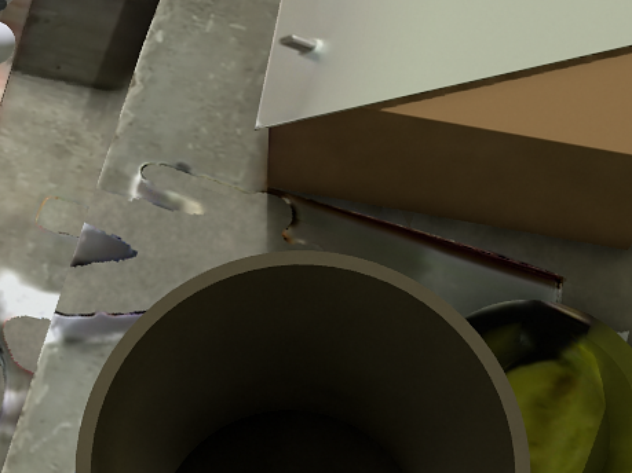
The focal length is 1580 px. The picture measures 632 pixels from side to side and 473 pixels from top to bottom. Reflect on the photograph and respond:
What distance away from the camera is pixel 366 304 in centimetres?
55.9

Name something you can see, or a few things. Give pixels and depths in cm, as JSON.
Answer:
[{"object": "cardboard box", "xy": [578, 149], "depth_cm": 63.5}]

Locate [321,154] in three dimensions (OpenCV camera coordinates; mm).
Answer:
(2, -36, 686)

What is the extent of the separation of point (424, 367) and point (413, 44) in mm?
142

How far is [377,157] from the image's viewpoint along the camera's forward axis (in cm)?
67.8

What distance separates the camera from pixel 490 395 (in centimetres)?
53.1

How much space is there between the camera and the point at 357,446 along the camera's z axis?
0.686 metres

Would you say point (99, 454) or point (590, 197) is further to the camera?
point (590, 197)

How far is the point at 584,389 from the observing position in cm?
70.1

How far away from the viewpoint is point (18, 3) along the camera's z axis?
31.23 inches

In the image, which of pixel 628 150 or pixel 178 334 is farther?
pixel 628 150

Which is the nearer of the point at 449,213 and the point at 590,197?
the point at 590,197

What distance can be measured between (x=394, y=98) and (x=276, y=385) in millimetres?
129

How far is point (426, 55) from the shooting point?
0.642 m

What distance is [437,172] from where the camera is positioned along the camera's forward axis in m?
0.683

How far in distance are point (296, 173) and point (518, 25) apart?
12.6cm

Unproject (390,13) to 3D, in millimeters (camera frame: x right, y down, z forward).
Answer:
(31, -92, 648)

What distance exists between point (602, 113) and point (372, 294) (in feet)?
0.488
